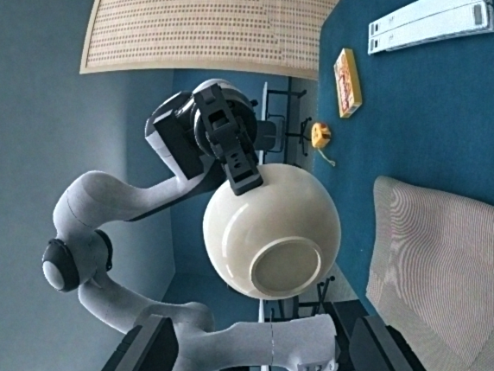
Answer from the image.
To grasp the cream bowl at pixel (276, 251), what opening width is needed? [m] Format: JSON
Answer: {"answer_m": 0.098}
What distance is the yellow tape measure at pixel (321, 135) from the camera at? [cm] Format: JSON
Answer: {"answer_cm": 62.4}
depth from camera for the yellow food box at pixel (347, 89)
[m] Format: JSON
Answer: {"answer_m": 0.465}
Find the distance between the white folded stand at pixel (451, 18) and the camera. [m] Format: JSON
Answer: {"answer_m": 0.158}
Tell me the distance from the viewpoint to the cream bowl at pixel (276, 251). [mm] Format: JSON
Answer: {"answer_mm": 144}
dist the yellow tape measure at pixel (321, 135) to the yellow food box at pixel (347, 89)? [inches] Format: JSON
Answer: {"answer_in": 7.0}
